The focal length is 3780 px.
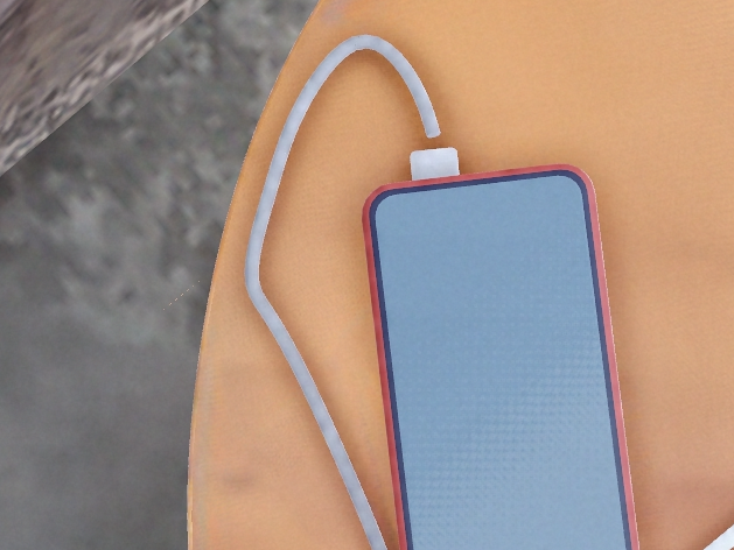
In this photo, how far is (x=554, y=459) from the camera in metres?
1.238

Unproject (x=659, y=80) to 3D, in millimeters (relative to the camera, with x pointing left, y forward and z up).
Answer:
(-101, 1298, 67)

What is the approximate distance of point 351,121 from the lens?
1.299m

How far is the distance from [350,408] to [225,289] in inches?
2.33

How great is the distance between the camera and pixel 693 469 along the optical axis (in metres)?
1.278

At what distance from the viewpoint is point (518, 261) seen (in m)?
1.248

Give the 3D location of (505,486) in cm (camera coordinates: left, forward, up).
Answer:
(-4.5, 123.7, -6.9)

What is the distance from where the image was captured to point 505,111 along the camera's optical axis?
1298 millimetres

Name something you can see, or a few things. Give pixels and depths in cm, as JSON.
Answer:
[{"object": "red cased phone", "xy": [522, 290], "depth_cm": 124.7}, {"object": "light grey charging cable", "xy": [264, 218], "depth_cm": 129.0}]

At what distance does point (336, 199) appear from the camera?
1296 millimetres

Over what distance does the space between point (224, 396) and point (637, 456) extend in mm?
142

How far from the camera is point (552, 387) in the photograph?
1.242 meters

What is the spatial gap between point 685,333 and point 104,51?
61.8 centimetres

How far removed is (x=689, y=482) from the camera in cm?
127.7

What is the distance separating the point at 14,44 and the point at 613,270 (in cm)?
52.9
